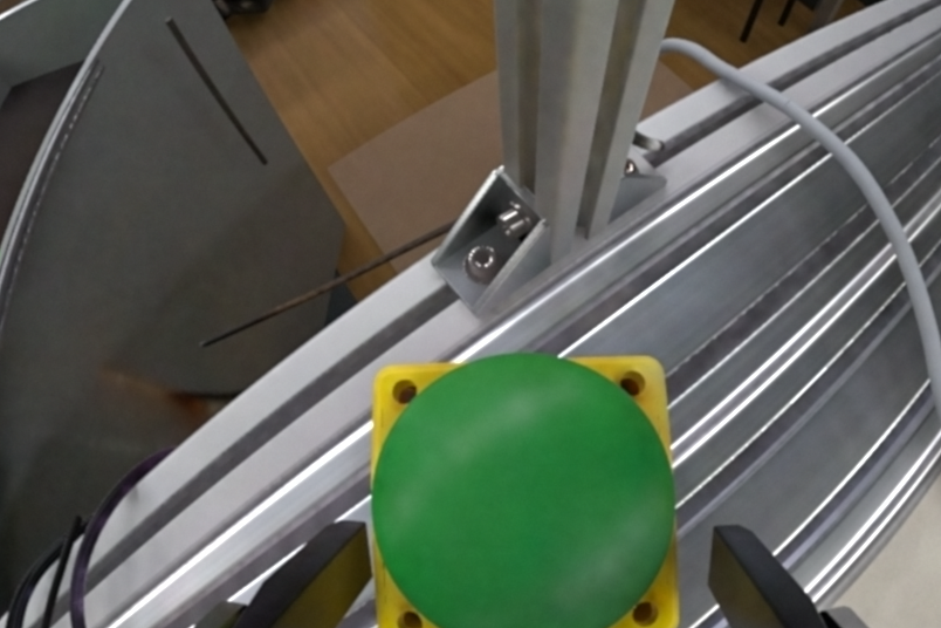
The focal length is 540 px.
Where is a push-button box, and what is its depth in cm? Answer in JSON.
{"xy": [537, 484], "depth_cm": 9.4}
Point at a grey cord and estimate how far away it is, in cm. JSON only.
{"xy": [934, 343], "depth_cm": 17.6}
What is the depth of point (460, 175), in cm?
105.4
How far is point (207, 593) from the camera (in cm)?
18.0
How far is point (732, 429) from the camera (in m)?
0.192
